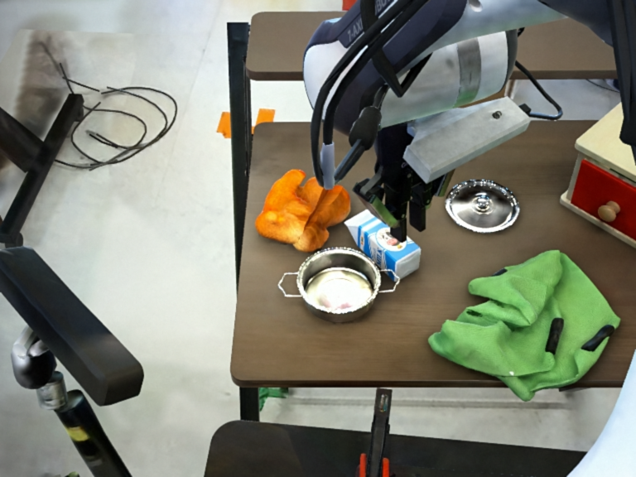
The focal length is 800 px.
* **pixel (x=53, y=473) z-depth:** 63 inches
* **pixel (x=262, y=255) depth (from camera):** 40 inches
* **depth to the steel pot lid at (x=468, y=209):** 42 inches
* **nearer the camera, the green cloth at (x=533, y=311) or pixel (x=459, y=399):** the green cloth at (x=533, y=311)
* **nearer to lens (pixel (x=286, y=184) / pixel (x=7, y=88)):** pixel (x=286, y=184)
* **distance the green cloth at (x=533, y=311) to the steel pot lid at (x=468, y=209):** 8 inches
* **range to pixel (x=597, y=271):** 39 inches
